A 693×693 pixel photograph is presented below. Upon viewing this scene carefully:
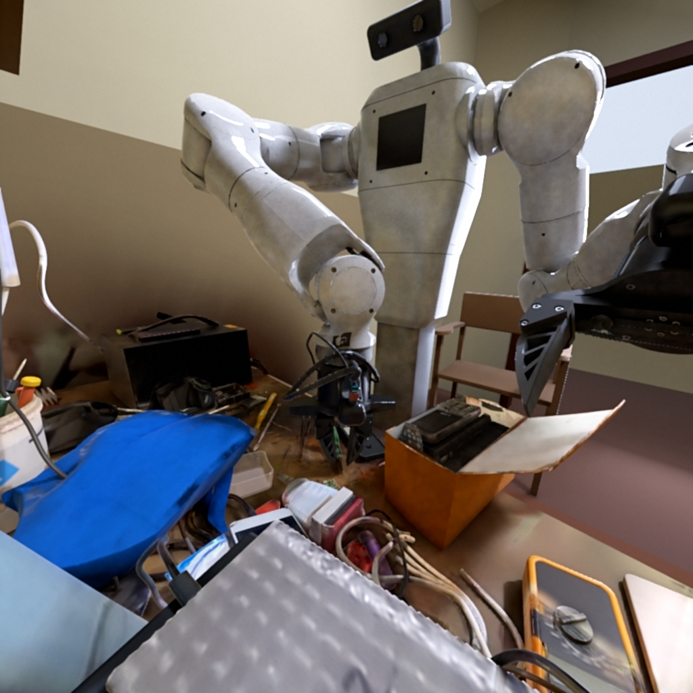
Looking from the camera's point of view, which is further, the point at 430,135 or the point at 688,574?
the point at 688,574

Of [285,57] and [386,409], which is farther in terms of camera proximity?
[285,57]

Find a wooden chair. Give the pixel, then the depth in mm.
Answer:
[469,373], 1679 mm

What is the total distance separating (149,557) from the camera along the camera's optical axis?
31.7cm

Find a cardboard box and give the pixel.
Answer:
[437, 508]

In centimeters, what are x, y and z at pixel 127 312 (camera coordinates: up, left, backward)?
(10.4, 66.6, -91.8)

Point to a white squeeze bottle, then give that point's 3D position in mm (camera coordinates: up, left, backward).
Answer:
(304, 501), at (-188, 51, -365)

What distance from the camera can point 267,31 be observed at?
1.044 metres

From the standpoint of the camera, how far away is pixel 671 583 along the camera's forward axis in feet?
1.013

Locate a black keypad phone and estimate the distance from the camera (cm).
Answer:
[438,428], 39.0 cm

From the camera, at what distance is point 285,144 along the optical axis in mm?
523

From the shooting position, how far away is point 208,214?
3.375 ft

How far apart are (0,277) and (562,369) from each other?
62.41 inches

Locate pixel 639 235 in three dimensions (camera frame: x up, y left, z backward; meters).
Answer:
(0.088, -0.233, -0.240)

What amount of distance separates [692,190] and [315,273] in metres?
0.352

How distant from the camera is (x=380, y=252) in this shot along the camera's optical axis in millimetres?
583

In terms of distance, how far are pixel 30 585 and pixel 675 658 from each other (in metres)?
0.445

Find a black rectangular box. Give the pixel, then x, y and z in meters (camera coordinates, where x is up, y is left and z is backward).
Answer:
[125, 369], at (-0.044, 0.419, -0.572)

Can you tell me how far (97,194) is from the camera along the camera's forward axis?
815 millimetres

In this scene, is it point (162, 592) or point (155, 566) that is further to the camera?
point (155, 566)

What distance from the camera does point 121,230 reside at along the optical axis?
0.867 m

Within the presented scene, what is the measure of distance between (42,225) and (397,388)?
958mm
